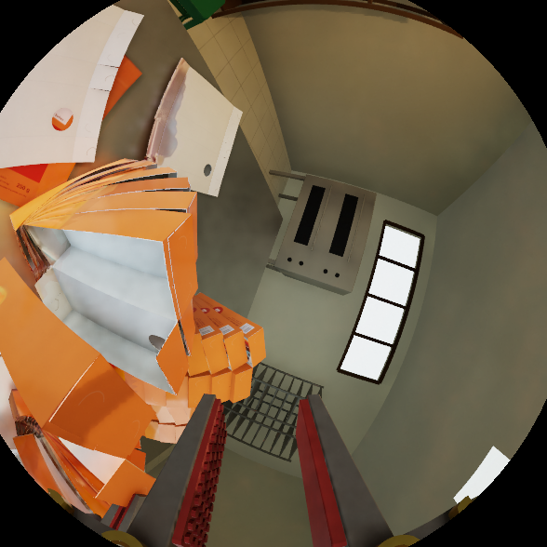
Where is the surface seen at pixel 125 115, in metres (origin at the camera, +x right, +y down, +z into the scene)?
(-0.288, -0.313, 0.263)

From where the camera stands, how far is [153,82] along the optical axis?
27.2cm

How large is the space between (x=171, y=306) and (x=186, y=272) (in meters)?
0.045

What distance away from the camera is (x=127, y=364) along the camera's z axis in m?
0.214

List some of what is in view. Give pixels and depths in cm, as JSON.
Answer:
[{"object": "box", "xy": [69, 406], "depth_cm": 4.8}]

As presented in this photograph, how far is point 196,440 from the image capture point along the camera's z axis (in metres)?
0.045

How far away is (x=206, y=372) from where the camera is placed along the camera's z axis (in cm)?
39.4

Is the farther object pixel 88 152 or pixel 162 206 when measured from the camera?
pixel 88 152

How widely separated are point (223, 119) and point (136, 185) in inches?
19.70

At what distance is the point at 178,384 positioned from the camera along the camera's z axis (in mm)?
205

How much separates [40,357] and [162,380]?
0.180 meters

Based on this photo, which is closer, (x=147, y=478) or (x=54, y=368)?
(x=54, y=368)

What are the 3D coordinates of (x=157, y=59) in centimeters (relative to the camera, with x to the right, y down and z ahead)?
(-24.2, -46.6, 23.9)

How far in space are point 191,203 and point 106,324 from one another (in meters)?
0.219

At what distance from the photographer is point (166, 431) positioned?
1.361ft

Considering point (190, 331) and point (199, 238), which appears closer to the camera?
point (190, 331)

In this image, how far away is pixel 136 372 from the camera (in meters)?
0.209

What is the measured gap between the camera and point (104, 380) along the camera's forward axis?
2.89 inches
